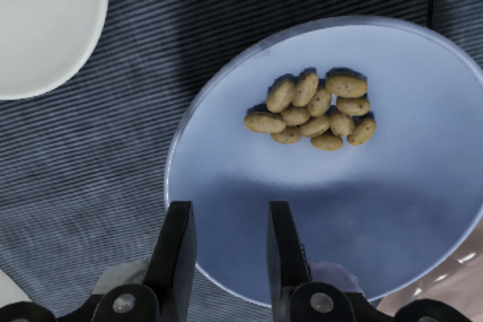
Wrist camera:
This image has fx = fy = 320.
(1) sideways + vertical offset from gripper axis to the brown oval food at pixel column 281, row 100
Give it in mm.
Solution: right: 26 millimetres, up: 17 millimetres
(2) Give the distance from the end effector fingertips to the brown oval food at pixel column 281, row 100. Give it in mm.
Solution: 96 millimetres
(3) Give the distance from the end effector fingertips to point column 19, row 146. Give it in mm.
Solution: 178 millimetres
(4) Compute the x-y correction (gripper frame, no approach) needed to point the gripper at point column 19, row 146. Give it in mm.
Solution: left: 141 millimetres, down: 17 millimetres
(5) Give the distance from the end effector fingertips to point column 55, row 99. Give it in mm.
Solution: 153 millimetres
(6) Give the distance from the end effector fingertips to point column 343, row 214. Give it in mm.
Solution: 131 millimetres
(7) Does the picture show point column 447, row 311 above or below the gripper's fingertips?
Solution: below
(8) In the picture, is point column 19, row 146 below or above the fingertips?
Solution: above
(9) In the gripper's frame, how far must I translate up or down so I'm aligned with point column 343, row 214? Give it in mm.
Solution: down: 59 millimetres
